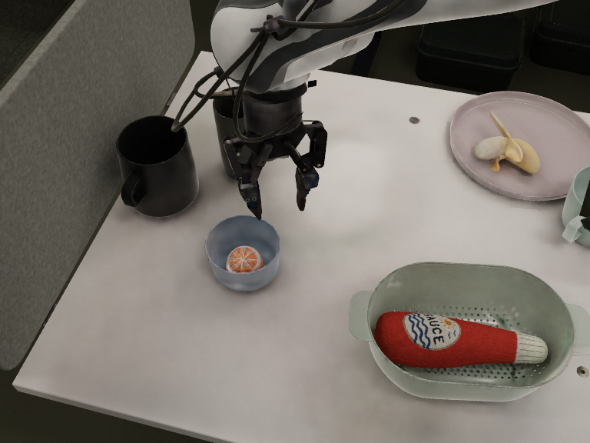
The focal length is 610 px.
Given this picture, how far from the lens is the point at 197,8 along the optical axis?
2.398 m

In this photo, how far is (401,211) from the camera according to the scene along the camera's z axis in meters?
1.022

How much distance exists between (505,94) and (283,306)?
0.628m

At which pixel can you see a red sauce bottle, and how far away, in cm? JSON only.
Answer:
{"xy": [395, 334], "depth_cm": 79.4}

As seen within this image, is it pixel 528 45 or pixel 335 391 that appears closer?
pixel 335 391

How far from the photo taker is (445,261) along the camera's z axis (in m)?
0.960

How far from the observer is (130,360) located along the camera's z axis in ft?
2.808

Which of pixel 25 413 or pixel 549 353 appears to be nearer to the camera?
pixel 549 353

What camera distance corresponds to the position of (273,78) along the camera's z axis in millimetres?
570

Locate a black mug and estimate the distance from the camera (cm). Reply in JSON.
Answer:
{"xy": [168, 175], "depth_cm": 94.1}

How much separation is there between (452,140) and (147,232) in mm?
556

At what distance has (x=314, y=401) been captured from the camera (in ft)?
2.687

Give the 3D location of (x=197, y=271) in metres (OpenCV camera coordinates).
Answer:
(-0.152, 0.077, 0.948)

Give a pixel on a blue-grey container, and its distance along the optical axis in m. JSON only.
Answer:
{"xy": [217, 243], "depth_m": 0.951}

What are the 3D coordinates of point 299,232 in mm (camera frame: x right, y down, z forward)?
(7, 18, 994)

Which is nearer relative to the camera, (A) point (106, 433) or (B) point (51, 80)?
(B) point (51, 80)

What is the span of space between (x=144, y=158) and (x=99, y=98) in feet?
0.496

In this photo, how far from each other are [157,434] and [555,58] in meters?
1.775

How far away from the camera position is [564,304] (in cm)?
79.9

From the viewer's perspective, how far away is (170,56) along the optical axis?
3.818 ft

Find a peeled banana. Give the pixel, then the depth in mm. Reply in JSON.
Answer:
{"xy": [520, 149], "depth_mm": 1021}
